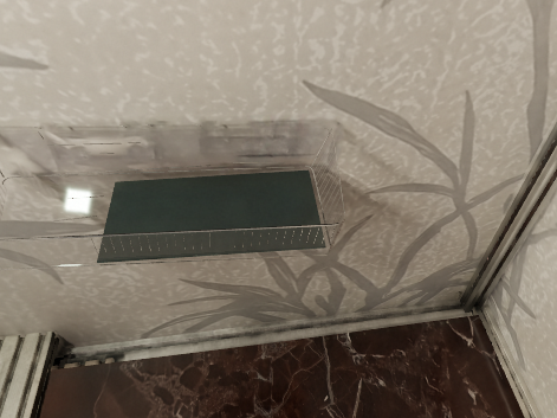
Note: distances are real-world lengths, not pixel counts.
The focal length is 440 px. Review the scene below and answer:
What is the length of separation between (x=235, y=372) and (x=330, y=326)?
7.54 inches

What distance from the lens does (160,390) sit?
0.699 meters

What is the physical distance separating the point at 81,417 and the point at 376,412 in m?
0.423

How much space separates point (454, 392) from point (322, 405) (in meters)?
0.207

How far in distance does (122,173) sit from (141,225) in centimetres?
7.4

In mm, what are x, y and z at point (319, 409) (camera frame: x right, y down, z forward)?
(67, 297, 668)

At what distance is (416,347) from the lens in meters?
0.722

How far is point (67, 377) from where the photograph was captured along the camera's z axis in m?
0.719

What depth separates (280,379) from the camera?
700 mm

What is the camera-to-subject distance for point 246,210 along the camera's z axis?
0.490 m

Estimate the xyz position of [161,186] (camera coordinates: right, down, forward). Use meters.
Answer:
(-0.124, -0.025, 0.510)

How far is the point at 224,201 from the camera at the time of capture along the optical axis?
0.497 meters

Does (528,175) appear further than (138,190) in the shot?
Yes

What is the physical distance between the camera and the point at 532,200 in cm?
58.1

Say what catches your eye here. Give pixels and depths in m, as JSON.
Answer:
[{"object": "clear plastic bin", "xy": [40, 191], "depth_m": 0.513}]

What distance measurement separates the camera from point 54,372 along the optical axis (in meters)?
0.725
